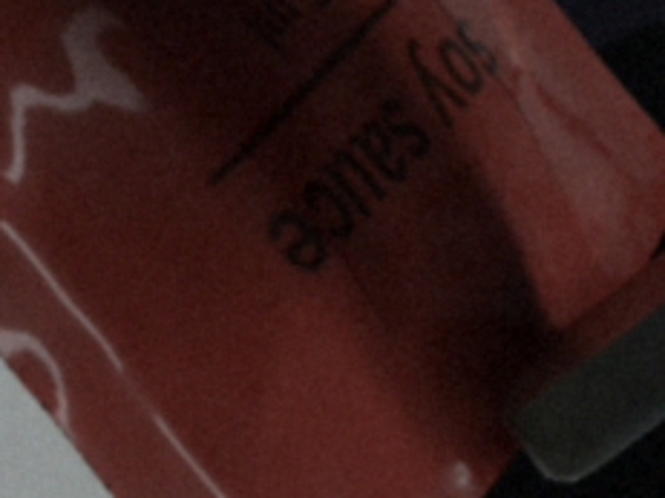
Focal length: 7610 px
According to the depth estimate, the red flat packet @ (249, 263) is 50.3 cm from the camera.
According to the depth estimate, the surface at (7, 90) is 49.7 cm from the camera.
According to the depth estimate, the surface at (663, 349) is 50.5 cm from the camera.
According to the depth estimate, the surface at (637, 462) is 207.1 cm from the camera.
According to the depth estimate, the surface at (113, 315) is 49.5 cm from the camera.
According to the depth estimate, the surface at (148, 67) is 50.6 cm from the camera.
